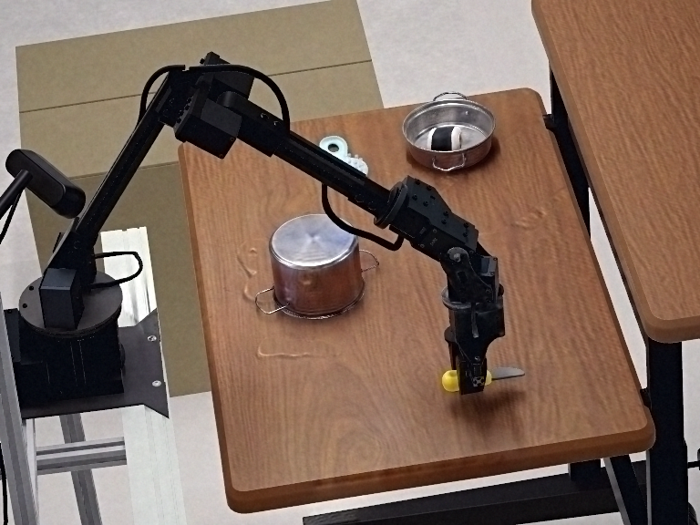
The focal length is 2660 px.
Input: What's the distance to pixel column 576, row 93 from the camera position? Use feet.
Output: 9.0
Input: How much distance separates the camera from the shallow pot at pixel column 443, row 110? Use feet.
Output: 9.6
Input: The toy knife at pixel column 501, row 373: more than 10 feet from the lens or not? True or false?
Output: False
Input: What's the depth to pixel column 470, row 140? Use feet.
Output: 9.6
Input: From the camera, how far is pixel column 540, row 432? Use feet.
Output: 8.3
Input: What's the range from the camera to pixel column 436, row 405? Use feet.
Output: 8.4
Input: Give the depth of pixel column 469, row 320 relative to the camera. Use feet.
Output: 8.2
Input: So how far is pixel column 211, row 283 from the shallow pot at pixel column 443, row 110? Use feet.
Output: 1.2
